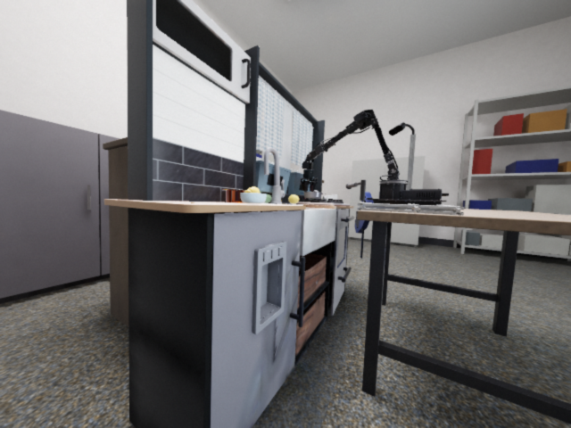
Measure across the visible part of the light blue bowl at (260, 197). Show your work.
True size ≈ 6.9 cm
Edge pixels: (241, 197), (265, 198)
Apparent size = √((265 − 241)² + (198 − 197)²) = 24 px
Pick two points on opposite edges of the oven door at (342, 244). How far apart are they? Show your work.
True size ≈ 48.5 cm
Edge pixels: (340, 298), (345, 208)
Apparent size = √((345 − 340)² + (298 − 208)²) = 90 px
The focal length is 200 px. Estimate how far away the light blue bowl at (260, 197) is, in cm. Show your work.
Distance from the camera = focal length × true size ÷ apparent size = 200 × 6.9 ÷ 24 = 57.5 cm
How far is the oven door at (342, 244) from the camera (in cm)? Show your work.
Distance from the camera = focal length × true size ÷ apparent size = 200 × 48.5 ÷ 90 = 107.8 cm
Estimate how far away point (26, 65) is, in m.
1.225
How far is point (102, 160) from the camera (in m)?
1.196
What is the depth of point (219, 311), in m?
0.350
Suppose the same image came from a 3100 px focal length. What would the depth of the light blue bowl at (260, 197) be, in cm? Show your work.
Distance from the camera = focal length × true size ÷ apparent size = 3100 × 6.9 ÷ 24 = 891.2 cm
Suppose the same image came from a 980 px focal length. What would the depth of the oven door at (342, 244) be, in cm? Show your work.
Distance from the camera = focal length × true size ÷ apparent size = 980 × 48.5 ÷ 90 = 528.1 cm
